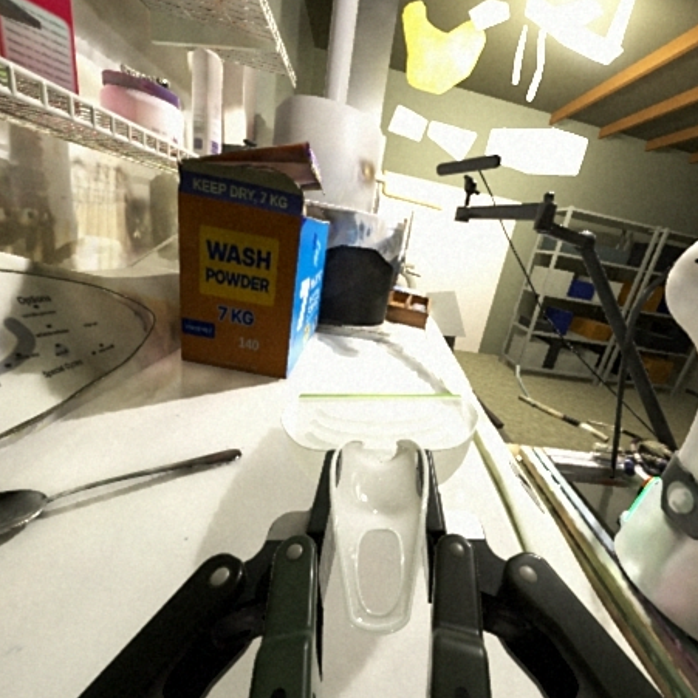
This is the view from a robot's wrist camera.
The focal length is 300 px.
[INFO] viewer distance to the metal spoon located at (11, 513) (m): 0.210
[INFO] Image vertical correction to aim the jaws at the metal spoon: down
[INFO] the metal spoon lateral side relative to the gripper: left
